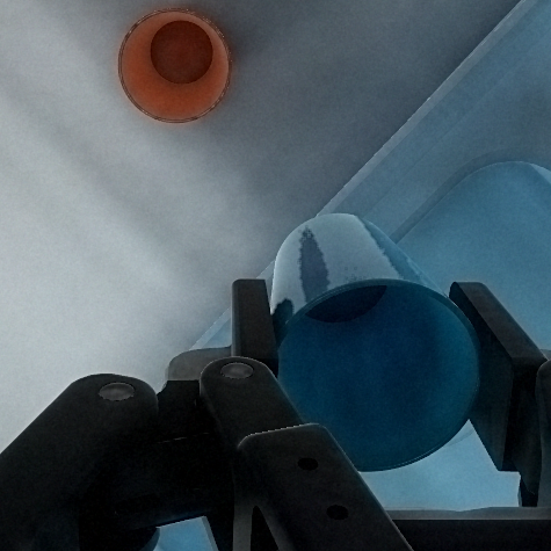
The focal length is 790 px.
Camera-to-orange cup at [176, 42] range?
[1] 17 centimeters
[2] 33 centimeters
2
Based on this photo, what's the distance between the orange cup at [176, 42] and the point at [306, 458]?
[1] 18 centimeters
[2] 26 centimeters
2
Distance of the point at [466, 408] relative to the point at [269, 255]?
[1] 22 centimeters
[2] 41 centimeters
1
